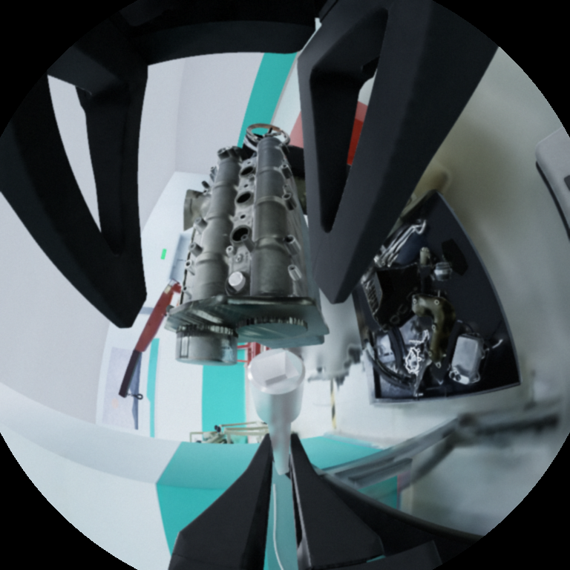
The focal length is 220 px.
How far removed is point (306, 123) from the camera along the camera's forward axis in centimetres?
4.9

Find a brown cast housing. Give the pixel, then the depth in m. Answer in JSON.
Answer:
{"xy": [437, 309], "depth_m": 0.592}

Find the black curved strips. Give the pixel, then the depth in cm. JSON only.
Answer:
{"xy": [371, 349], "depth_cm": 93.9}

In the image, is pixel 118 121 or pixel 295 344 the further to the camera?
pixel 295 344

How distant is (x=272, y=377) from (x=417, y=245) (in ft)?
2.94

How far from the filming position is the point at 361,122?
779 mm

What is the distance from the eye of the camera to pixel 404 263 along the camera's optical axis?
32.54 inches

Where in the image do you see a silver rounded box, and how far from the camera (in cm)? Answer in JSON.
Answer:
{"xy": [468, 358], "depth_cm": 45.0}

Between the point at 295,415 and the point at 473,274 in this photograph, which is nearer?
the point at 295,415

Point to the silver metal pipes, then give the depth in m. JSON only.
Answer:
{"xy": [381, 264], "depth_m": 0.911}

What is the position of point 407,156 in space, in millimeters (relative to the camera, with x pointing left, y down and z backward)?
(-16, -17, -23)

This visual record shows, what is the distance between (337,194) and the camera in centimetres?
4.7

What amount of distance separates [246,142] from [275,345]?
0.66m

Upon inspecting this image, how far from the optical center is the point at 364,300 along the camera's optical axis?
3.503 feet

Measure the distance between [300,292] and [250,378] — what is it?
259 mm

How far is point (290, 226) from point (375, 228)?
0.30 metres

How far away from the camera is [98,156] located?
34mm

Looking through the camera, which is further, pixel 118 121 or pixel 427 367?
pixel 427 367

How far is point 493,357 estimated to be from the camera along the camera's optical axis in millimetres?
408

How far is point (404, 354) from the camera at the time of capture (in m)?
0.74

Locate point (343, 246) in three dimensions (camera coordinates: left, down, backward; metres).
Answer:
(-0.011, -0.007, -0.039)

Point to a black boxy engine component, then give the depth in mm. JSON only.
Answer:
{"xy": [389, 290], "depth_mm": 795}
